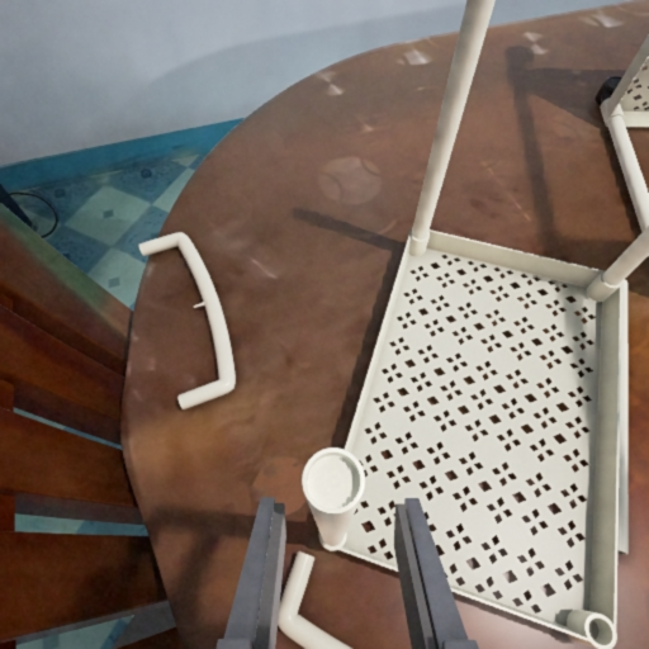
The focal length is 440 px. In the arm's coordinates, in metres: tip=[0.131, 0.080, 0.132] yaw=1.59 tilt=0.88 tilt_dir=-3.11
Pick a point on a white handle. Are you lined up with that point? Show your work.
White handle: pixel (298, 629)
Where the gripper would land, going straight down: (335, 543)
Error right in the picture ~ -0.026 m
Error up in the picture ~ -0.053 m
Picture right, in the arm's axes = (cos(yaw), sin(yaw)) = (cos(1.59), sin(1.59)) = (-0.019, 1.000)
Picture up, in the arm's axes = (-sin(yaw), cos(yaw)) = (-1.000, -0.019)
Move = error right * picture right + error up * picture up = -0.026 * (-0.019, 1.000) + (-0.053) * (-1.000, -0.019) = (0.053, -0.025) m
Target = tip + move = (0.131, 0.080) + (0.053, -0.025) = (0.184, 0.055) m
Length of the move = sqrt(0.053**2 + (-0.025)**2) = 0.059 m
Lined up (within 0.02 m)? 0.059 >= 0.02, so no
